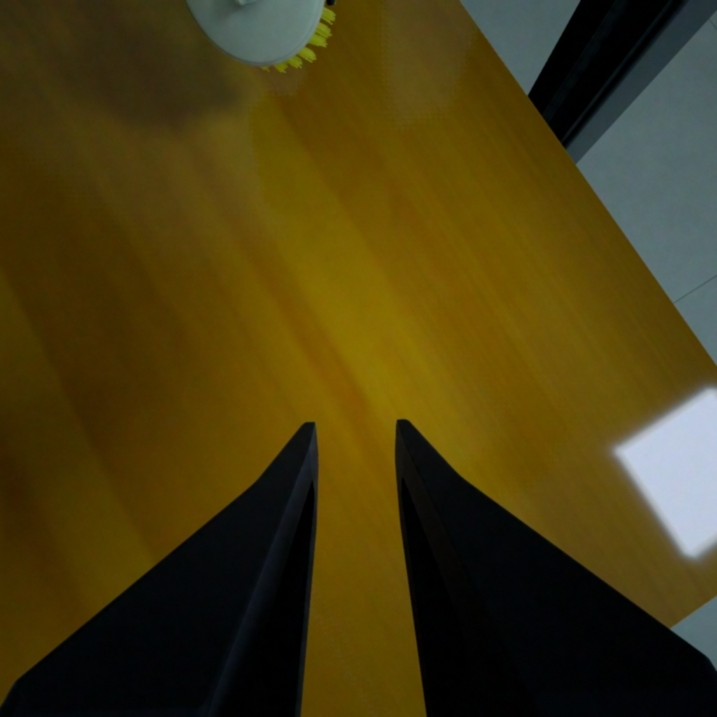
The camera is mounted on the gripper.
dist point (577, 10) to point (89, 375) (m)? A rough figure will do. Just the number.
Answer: 0.62
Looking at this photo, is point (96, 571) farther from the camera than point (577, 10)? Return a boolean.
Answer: false
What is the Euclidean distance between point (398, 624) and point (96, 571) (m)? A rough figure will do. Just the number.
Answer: 0.18
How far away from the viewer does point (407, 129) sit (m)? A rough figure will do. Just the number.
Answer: 0.29
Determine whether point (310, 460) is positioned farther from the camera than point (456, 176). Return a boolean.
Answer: false
